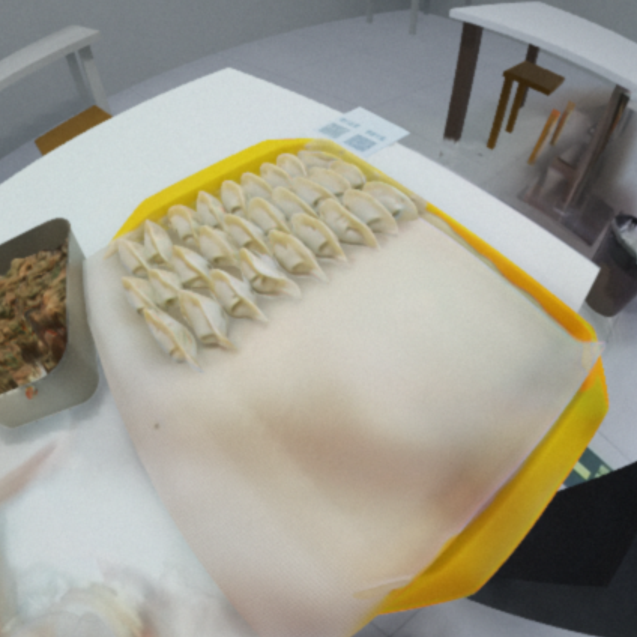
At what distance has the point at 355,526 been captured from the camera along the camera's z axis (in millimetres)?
213

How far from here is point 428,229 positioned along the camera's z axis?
33.6 centimetres

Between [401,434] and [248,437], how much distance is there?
101 mm

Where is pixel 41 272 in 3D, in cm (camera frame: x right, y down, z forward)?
(-24.8, -3.5, 27.9)

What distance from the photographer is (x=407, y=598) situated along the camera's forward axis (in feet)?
0.564

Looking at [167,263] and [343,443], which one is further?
[167,263]

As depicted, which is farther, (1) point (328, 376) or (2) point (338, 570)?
(1) point (328, 376)

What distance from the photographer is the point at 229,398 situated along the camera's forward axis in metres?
0.259

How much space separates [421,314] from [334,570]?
0.648 feet

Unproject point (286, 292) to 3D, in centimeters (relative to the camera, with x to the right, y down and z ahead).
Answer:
(-2.6, -2.1, 30.3)

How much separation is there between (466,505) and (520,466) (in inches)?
1.78

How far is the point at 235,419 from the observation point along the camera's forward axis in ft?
0.809

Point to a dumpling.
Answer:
[152, 242]

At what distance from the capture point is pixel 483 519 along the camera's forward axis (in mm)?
198

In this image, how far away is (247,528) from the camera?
0.647 ft

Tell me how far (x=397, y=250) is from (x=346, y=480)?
0.201 m

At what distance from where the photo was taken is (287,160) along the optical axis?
37.8 cm

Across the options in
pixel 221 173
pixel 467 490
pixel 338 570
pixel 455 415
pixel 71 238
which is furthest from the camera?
pixel 221 173
